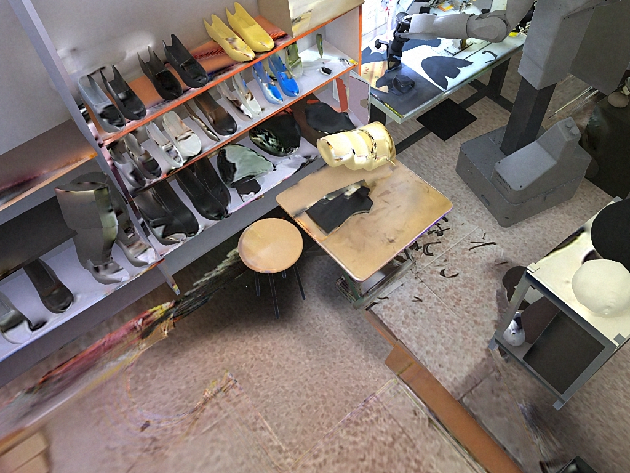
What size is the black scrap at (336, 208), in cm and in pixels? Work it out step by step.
Actual size ≈ 31.8 cm
Edge pixels: (313, 222), (370, 189)
Size in pixels = √((370 - 313)² + (222 - 189)²) = 66 px
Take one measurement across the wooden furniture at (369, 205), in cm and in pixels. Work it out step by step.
Actual size ≈ 62.5 cm
Edge pixels: (318, 255), (409, 169)
Size in pixels = √((409 - 318)² + (255 - 169)²) = 125 px
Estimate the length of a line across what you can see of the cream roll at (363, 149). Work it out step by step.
Actual size ≈ 34.2 cm
Edge pixels: (325, 161), (393, 141)
Size in pixels = √((393 - 325)² + (161 - 141)²) = 71 px
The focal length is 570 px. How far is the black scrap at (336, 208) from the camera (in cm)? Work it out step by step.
Distance from the camera = focal length · actual size / size in pixels = 570 · 31.8 / 66 = 274.6 cm
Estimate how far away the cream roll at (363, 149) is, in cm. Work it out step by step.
Distance from the camera = focal length · actual size / size in pixels = 570 · 34.2 / 71 = 274.6 cm
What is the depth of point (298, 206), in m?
2.643
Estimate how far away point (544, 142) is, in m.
2.812
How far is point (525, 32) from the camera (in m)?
2.957
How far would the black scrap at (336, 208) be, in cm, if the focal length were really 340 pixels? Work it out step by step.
Distance from the camera = focal length · actual size / size in pixels = 340 · 31.8 / 66 = 163.8 cm
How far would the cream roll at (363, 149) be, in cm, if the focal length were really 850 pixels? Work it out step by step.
Distance from the camera = focal length · actual size / size in pixels = 850 · 34.2 / 71 = 409.4 cm
